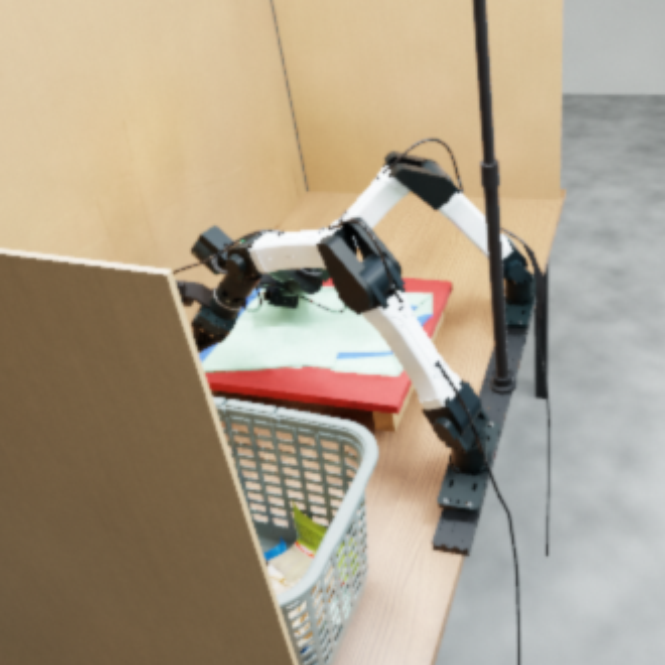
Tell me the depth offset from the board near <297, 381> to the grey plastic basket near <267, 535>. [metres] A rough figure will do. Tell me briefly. Just about -0.2 meters.
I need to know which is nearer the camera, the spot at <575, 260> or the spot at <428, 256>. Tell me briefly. The spot at <428, 256>, I think.
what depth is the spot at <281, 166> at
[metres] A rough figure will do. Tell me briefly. I'd estimate 2.2 meters.
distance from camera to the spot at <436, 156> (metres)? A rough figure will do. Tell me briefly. I'd say 2.1 meters.
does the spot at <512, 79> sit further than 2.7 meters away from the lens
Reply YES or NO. NO.
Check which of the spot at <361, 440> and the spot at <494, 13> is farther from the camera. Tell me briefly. I think the spot at <494, 13>.
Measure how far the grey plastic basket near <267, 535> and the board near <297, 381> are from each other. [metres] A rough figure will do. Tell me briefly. approx 0.3 meters
